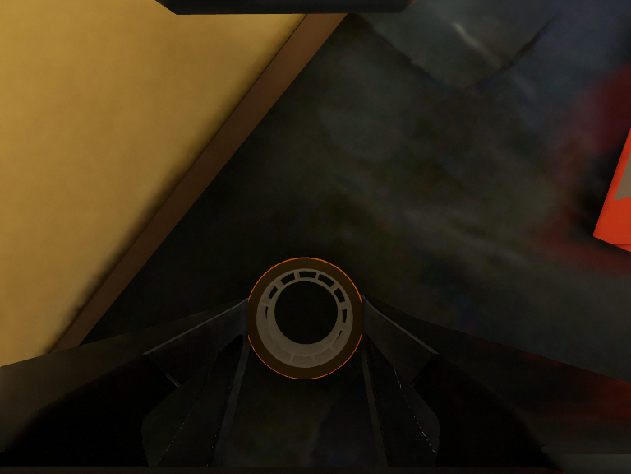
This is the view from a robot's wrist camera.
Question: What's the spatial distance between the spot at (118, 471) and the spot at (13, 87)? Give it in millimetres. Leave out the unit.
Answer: 138

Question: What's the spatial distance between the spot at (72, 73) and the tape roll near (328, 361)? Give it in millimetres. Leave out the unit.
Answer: 136

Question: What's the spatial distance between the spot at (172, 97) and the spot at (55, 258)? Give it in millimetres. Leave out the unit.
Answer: 71

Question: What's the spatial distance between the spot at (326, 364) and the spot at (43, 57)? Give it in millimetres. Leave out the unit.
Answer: 148

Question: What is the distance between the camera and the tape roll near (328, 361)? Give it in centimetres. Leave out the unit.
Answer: 9.5

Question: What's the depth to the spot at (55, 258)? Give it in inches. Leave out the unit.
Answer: 3.8

